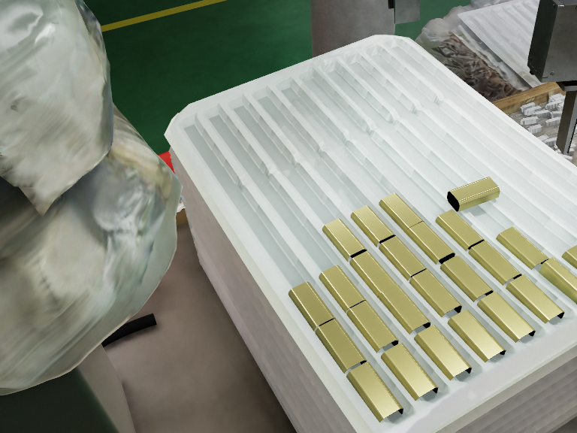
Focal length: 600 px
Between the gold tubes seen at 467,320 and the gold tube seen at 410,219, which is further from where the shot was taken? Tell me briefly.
The farther one is the gold tube.
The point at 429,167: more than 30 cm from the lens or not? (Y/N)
Y
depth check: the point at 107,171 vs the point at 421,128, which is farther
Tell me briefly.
The point at 421,128 is further.
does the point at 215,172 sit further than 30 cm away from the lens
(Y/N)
Y
